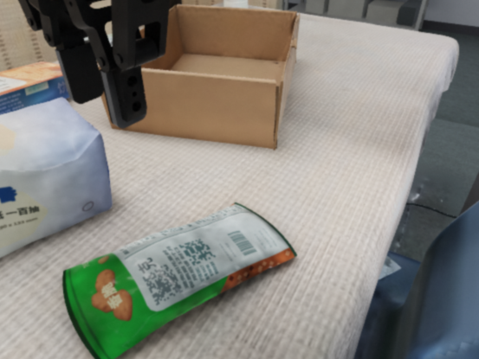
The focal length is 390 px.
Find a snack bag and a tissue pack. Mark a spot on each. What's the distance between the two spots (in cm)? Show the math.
Snack bag: pixel (229, 236), depth: about 36.6 cm
Tissue pack: pixel (2, 200), depth: about 35.5 cm
Offset in the image plane: about 21.2 cm
Depth offset = 36.6 - 35.5 = 1.1 cm
Straight-line distance = sqrt(offset in the image plane^2 + depth offset^2) = sqrt(21.2^2 + 1.1^2) = 21.2 cm
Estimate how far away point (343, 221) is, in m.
0.429
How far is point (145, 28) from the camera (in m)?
0.199
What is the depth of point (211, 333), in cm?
31.7
